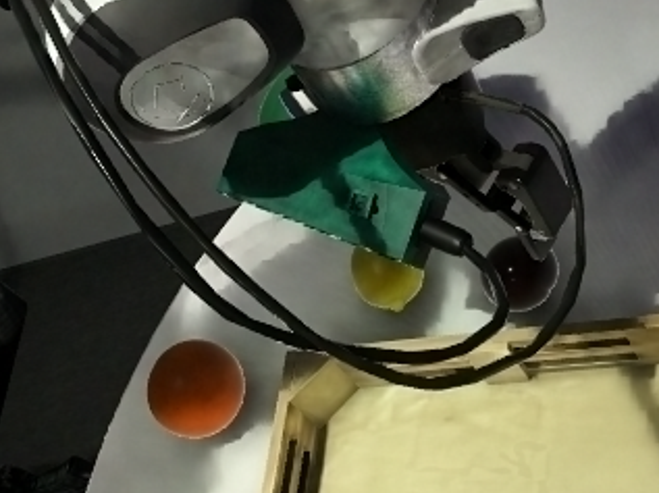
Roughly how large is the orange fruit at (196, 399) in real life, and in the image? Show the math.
Real size: about 7.0 cm
Edges: (196, 339), (196, 438)
Apparent size = 438 - 339 = 99 px
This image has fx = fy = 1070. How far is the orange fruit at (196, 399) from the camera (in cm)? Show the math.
Depth = focal length * real size / apparent size = 1070 * 7.0 / 99 = 75.7 cm
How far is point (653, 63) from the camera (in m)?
0.822
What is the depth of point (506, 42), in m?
0.533
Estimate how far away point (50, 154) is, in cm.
190.0
